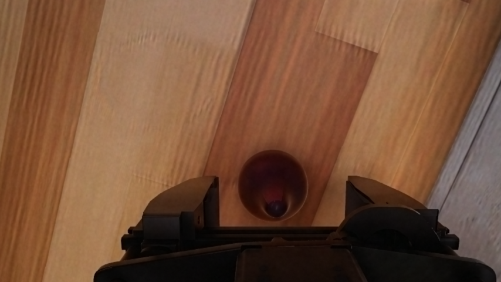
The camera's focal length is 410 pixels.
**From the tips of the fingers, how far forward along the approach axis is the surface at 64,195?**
about 31 mm

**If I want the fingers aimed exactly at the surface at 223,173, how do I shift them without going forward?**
26 mm left; 3 mm up

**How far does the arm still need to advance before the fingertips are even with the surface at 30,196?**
about 31 mm

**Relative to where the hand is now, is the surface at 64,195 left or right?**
left

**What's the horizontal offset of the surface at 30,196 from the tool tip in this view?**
120 mm left

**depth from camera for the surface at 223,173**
about 196 mm

